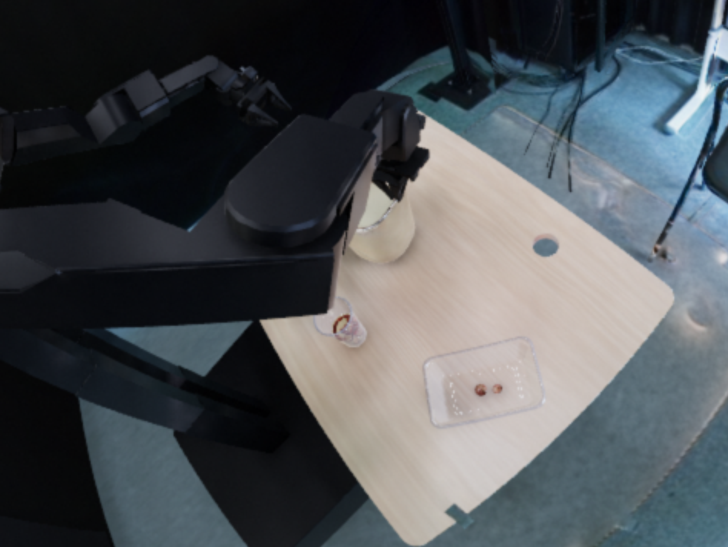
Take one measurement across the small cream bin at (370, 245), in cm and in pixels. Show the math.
Actual size ≈ 12.7 cm
Opposite edges: (361, 257), (412, 215)
Size in pixels = √((412 - 361)² + (257 - 215)²) = 66 px
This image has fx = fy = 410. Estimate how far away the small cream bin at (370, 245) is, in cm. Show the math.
Distance from the camera = focal length · actual size / size in pixels = 410 · 12.7 / 66 = 78.9 cm
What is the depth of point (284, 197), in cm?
27.1
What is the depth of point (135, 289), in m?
0.227
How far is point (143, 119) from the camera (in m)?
0.745
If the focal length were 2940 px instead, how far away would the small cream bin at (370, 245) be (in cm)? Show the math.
Distance from the camera = focal length · actual size / size in pixels = 2940 · 12.7 / 66 = 565.7 cm
